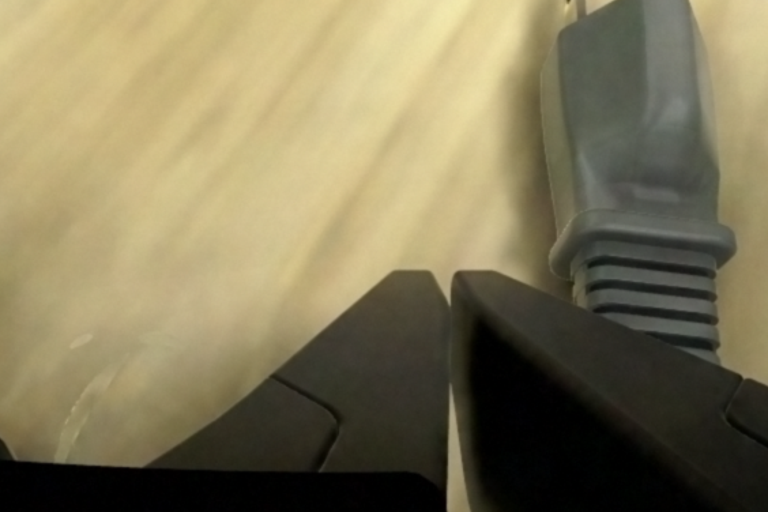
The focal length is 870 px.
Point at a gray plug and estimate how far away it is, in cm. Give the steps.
Pixel: (658, 191)
Opposite edges: (544, 140), (717, 131)
Apparent span = √((717 - 544)² + (140 - 131)²) = 173 px
True span ≈ 2.3 cm
Distance from the camera = focal length · true span / apparent span = 870 · 2.3 / 173 = 11.6 cm
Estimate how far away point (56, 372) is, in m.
0.11
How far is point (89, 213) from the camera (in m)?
0.12
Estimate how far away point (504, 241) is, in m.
0.13
